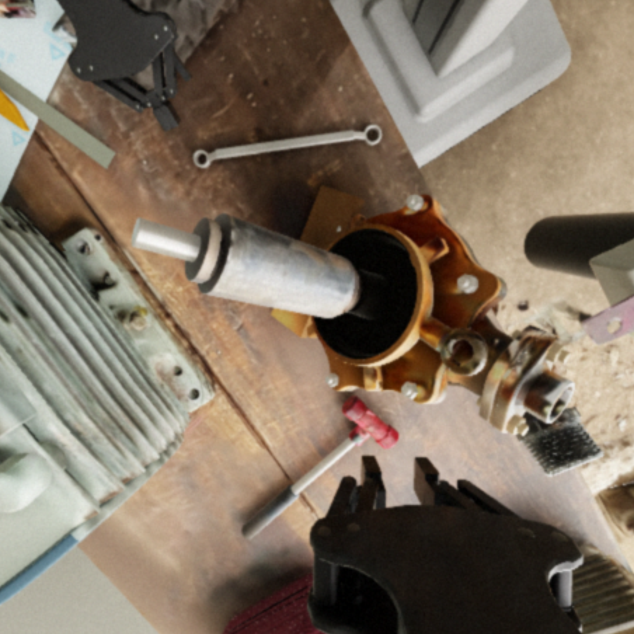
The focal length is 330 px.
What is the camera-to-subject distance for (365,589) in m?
0.117

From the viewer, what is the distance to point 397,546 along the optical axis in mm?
107

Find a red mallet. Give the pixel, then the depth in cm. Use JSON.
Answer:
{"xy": [286, 497], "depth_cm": 50.1}

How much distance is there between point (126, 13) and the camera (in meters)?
0.238

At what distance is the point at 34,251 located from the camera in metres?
0.328

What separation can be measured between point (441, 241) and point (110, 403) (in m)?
0.351

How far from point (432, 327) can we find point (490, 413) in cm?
7.3

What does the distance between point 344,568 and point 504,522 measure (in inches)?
2.37

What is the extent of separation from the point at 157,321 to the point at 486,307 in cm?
39.5

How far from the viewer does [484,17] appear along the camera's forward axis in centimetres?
55.2

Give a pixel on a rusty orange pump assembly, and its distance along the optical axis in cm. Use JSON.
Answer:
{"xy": [418, 317], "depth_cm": 24.7}

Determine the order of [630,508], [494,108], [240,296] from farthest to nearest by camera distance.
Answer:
[630,508] > [494,108] > [240,296]

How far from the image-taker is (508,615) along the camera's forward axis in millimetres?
84

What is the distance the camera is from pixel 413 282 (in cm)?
28.4

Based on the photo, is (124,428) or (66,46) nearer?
(124,428)

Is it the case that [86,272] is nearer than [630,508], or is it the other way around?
[86,272]

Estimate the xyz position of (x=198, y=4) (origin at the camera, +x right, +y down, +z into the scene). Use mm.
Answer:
(-126, -334, 335)

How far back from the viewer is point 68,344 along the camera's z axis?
1.058 feet

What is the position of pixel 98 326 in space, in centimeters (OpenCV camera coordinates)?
(-23.6, 0.8, 35.8)
